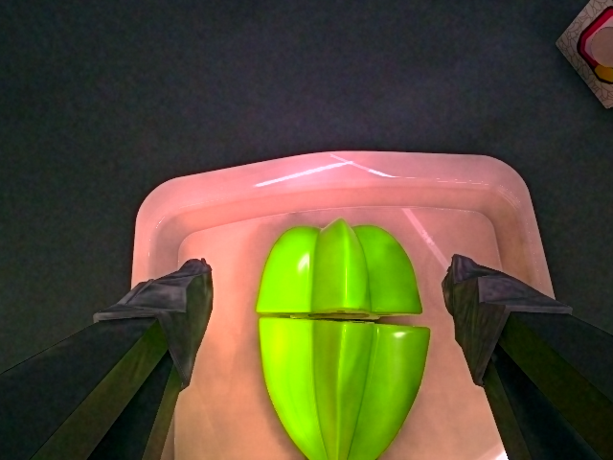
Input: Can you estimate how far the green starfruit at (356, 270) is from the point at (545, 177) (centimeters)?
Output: 10.4 centimetres
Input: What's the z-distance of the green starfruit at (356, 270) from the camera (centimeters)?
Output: 11.5 centimetres
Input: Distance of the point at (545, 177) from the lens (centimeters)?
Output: 16.7 centimetres
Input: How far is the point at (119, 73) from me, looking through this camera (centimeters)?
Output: 18.5 centimetres
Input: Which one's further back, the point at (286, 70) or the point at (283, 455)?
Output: the point at (286, 70)
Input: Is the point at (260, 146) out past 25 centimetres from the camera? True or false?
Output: false
